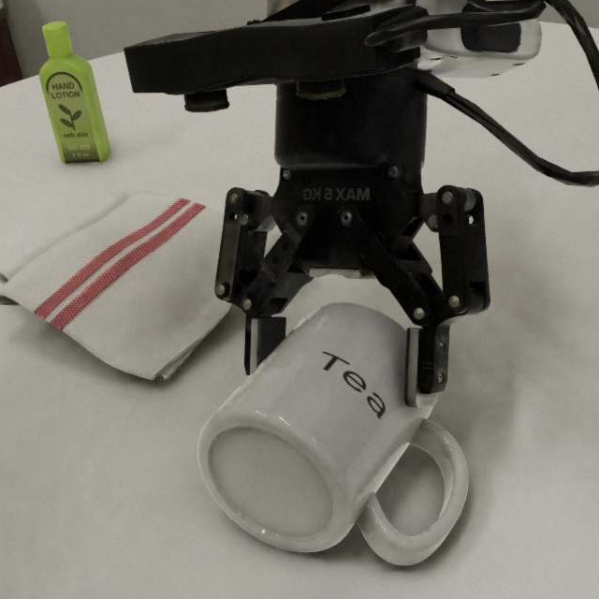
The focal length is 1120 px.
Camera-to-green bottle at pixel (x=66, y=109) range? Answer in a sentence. The distance from the camera to the green bottle at pixel (x=66, y=109) is 93 cm.
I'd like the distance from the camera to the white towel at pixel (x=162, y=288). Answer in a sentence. The camera sees the white towel at pixel (x=162, y=288) at a depth of 70 cm.
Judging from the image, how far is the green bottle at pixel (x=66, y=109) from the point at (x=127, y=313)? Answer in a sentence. In the real scene, the green bottle at pixel (x=66, y=109) and the point at (x=127, y=313) are separated by 30 cm, point to point.
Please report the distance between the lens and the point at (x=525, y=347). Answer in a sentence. The image puts the point at (x=525, y=347) at a depth of 65 cm.
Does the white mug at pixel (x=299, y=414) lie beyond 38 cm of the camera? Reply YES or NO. YES
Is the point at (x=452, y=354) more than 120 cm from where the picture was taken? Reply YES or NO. NO
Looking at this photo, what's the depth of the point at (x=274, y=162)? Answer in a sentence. Seen from the camera, the point at (x=274, y=162) lies at a depth of 91 cm.
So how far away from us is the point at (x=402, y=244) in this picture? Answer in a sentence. Along the camera's viewing axis, the point at (x=402, y=244) is 54 cm out.
